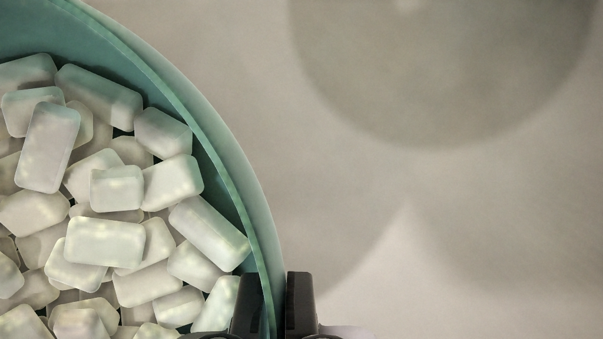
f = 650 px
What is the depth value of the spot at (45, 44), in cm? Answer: 19.5 cm
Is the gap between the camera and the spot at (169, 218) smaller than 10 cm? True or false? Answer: false
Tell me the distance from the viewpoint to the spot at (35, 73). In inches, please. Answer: 7.5 in
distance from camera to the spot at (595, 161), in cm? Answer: 22.1 cm
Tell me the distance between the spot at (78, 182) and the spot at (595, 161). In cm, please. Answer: 16.7 cm
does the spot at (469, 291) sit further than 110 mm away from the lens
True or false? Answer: true
